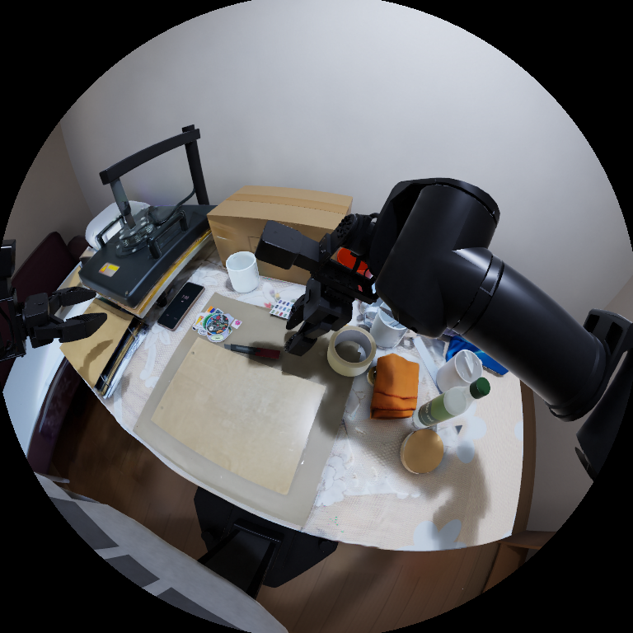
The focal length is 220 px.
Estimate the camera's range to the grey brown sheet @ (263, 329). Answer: roughly 507 mm
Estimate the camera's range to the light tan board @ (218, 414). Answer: roughly 382 mm
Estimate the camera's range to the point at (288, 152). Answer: roughly 708 mm
